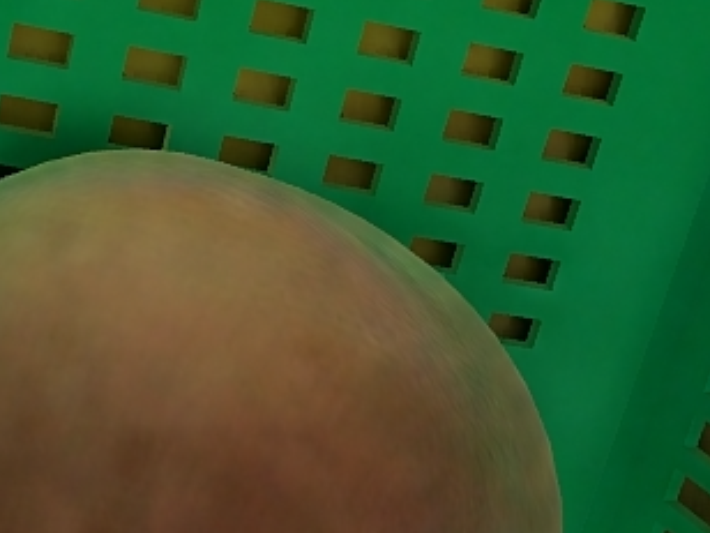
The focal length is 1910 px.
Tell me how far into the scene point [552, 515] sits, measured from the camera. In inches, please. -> about 6.8 inches
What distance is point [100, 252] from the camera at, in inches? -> about 5.8 inches
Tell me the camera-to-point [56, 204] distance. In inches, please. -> about 6.0 inches
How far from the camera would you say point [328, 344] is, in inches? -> about 5.8 inches
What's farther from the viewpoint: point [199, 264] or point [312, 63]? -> point [312, 63]
